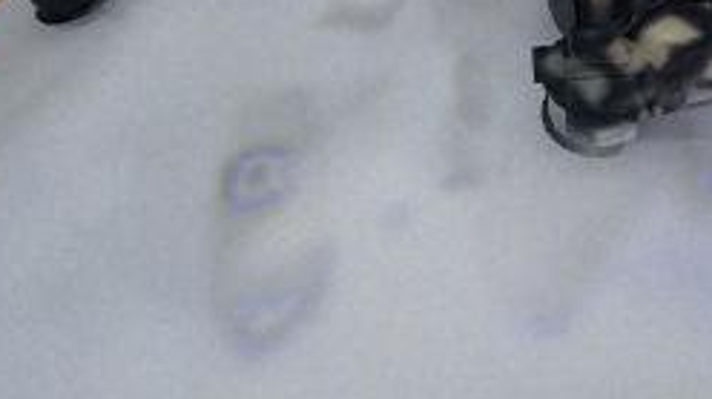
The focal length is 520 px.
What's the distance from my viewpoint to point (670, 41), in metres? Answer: 0.130
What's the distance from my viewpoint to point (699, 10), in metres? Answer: 0.130
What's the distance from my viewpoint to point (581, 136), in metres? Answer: 0.144
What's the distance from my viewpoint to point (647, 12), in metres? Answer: 0.137
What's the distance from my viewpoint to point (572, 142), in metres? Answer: 0.151
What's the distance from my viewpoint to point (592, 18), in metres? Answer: 0.154
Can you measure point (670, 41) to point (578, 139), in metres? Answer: 0.039
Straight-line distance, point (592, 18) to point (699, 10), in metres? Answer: 0.033
